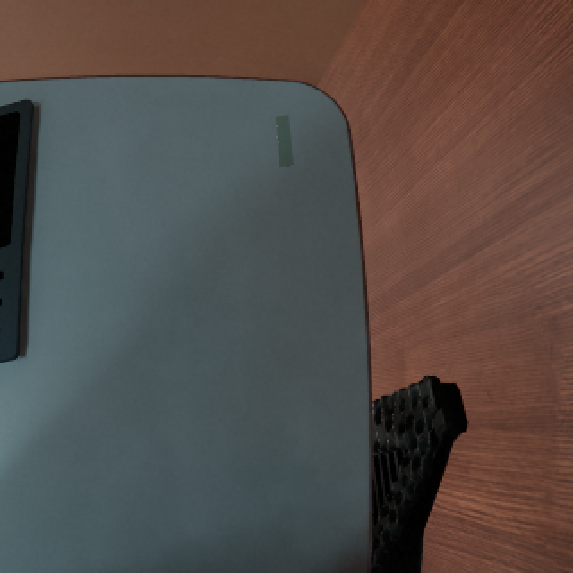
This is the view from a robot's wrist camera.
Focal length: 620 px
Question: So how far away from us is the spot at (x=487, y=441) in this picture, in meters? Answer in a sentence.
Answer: Looking through the camera, the spot at (x=487, y=441) is about 0.313 m away.

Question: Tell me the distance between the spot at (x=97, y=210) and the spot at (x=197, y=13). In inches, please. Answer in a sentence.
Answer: The spot at (x=97, y=210) and the spot at (x=197, y=13) sit about 18.5 in from each other.

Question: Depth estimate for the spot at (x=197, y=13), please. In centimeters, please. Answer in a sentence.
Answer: Seen from the camera, the spot at (x=197, y=13) lies at a depth of 49.9 cm.

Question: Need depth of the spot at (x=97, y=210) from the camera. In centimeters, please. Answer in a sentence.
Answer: Along the camera's viewing axis, the spot at (x=97, y=210) is 8.8 cm out.

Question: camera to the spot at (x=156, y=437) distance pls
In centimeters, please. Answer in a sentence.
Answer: The distance between the lens and the spot at (x=156, y=437) is 8.1 cm.

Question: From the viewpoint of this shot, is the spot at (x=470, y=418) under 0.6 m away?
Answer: yes

